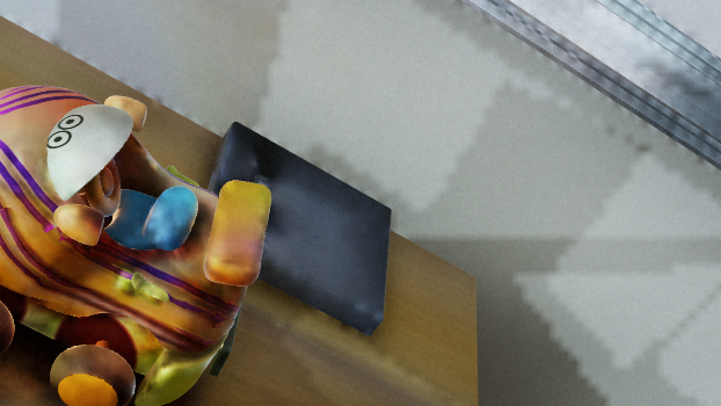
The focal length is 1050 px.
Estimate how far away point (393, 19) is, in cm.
50.1
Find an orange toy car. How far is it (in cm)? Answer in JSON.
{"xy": [65, 240], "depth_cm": 34.0}
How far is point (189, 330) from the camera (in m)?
0.36
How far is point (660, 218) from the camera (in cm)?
56.2
